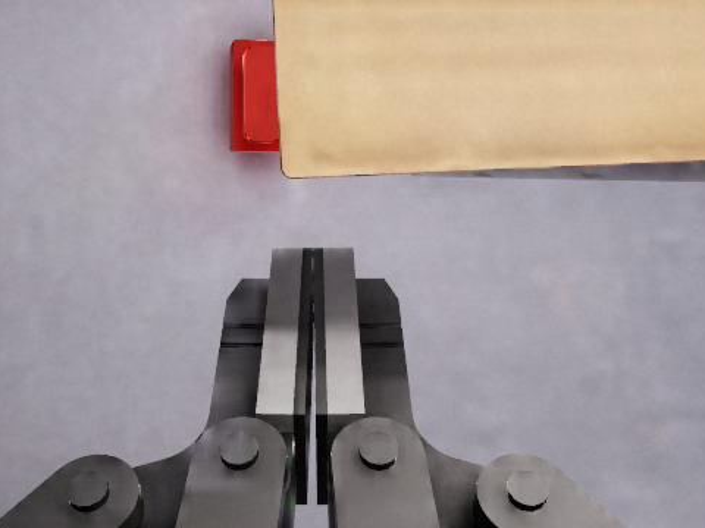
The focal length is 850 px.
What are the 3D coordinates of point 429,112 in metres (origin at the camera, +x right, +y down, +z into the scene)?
(0.009, -0.018, 0.102)

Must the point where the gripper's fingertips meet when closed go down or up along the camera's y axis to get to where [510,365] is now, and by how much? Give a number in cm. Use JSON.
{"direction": "down", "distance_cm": 2.6}

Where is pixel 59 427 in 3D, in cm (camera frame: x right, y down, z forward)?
(-8.9, 5.0, 25.6)

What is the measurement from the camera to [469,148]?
0.102m

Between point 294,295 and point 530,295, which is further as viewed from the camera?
point 530,295

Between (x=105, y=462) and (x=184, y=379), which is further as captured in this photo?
(x=184, y=379)

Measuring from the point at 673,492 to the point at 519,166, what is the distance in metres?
0.237

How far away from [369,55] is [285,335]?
44 mm

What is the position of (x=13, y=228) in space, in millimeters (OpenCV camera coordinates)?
(-100, -11, 247)

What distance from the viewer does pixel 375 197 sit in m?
0.268

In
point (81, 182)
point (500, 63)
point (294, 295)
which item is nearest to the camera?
point (500, 63)

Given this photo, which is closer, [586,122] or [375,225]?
[586,122]

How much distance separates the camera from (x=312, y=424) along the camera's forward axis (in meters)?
0.272

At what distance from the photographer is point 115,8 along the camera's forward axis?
246mm

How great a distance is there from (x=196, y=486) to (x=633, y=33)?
76 millimetres

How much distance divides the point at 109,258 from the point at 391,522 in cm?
17.4

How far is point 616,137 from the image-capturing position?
10.3cm

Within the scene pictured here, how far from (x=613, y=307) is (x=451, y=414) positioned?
0.215ft

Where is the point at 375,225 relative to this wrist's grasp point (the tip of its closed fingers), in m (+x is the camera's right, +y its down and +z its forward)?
(0.014, -0.021, 0.125)

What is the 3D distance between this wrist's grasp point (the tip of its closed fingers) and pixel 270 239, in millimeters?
122

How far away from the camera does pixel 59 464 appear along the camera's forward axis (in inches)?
10.14

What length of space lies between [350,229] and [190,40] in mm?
75

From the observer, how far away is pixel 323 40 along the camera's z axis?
3.92 inches

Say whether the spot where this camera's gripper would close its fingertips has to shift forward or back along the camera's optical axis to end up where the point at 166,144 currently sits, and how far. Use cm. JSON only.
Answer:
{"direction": "forward", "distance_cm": 11.0}

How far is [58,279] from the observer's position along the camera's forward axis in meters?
0.251

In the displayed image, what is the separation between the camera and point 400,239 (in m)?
0.271

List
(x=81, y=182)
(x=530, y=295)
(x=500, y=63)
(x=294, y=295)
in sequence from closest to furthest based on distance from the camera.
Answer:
(x=500, y=63)
(x=294, y=295)
(x=81, y=182)
(x=530, y=295)
